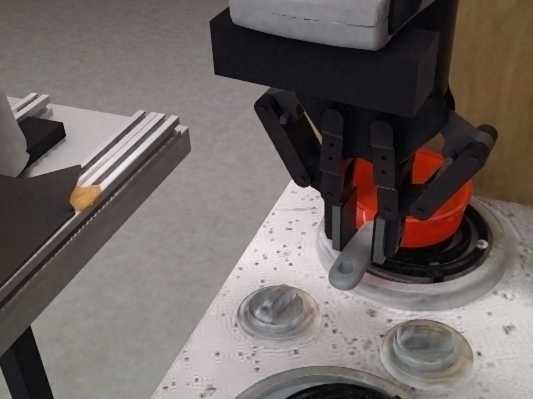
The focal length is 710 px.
Does the stove knob at 439,346 measure wider than 2.6 inches across? Answer yes or no. -> no
How far does the camera sit from the stove knob at 439,346? Report lengths in inches. A rough figure will do. -> 17
